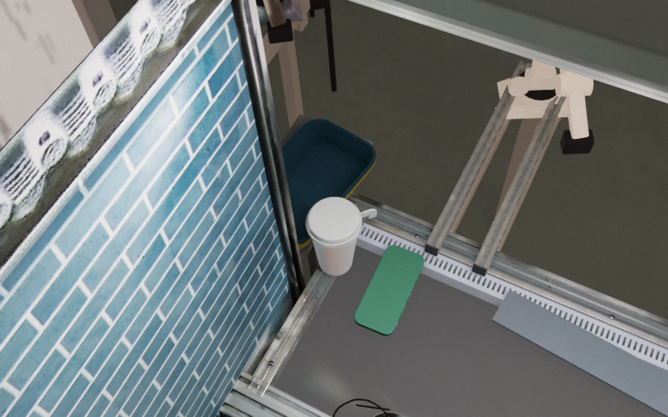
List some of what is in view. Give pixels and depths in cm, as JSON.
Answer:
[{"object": "green slab", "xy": [396, 292], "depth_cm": 150.1}, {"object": "white lidded container", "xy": [339, 257], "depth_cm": 144.8}]

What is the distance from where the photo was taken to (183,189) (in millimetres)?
917

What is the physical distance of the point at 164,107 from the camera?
0.804m

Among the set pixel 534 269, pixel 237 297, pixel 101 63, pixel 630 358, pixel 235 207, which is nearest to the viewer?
pixel 101 63

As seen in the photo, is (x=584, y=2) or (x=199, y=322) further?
(x=199, y=322)

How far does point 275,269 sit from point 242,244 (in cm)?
21.6

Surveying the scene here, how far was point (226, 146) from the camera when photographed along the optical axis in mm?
987

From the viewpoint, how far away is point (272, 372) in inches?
56.45

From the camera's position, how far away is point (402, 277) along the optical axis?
1520 millimetres

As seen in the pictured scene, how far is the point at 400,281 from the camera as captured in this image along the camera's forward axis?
1514mm

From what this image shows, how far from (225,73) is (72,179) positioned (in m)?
0.279

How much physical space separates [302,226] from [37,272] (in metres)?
0.923

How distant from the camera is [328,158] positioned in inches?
66.79

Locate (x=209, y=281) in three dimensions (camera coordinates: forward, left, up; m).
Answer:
(1.109, 0.192, -0.112)

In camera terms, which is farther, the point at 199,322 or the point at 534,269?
the point at 534,269

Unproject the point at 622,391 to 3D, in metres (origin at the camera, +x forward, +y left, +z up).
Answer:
(1.378, -0.553, -0.352)

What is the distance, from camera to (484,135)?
168.9 centimetres

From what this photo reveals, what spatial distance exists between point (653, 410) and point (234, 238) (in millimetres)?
865
